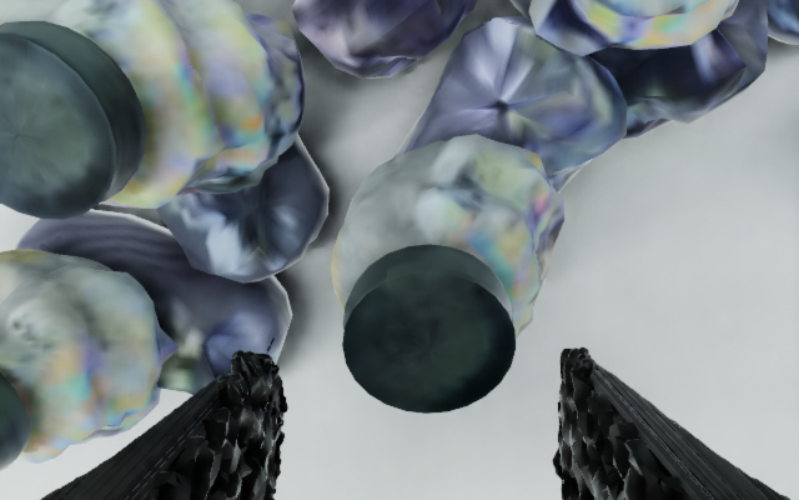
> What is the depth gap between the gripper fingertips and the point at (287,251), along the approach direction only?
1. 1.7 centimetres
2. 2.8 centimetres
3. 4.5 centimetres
3. 4.5 centimetres
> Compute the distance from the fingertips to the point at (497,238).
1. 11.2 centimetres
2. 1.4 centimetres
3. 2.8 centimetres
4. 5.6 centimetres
3. 2.8 centimetres
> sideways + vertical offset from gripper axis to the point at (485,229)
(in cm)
1.1 centimetres to the right, 1.7 centimetres up.
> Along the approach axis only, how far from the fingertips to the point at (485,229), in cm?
1.9 centimetres.
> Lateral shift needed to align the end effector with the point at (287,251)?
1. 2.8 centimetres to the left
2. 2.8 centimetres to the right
1. 2.8 centimetres to the left
